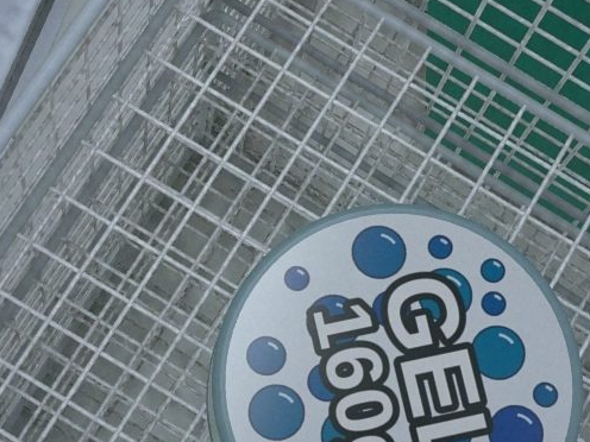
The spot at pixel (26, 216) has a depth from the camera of 40 centimetres.
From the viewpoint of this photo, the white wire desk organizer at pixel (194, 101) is 41 centimetres away.
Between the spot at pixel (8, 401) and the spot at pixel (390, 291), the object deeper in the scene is the spot at pixel (8, 401).
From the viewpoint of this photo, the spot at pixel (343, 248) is 33 centimetres away.
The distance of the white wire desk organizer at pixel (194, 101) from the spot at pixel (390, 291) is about 10 centimetres.
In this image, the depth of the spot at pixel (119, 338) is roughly 60 centimetres.
